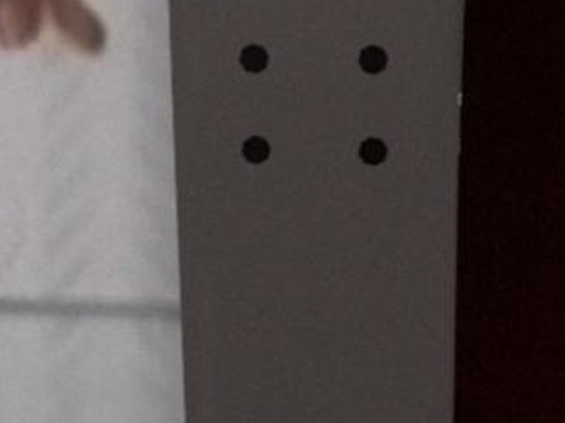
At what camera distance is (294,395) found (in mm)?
90

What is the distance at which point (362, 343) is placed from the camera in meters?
0.088

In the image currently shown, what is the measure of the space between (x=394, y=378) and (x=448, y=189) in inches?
0.63

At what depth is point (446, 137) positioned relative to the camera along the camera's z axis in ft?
0.273

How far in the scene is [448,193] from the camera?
8.4 cm

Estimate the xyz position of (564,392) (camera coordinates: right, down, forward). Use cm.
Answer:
(9.0, 5.8, 34.9)

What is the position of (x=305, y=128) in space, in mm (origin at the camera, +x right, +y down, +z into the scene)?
(2, -6, 85)

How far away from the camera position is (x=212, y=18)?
0.084 meters

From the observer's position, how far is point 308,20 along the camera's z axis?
83 millimetres

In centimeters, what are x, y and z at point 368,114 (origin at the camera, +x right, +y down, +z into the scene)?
(0.6, -0.7, 8.4)

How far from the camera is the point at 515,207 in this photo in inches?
13.48

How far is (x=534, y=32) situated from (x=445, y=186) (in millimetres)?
262

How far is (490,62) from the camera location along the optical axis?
1.104 feet

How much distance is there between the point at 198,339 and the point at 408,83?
0.088 feet

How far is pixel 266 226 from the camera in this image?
8.7 centimetres
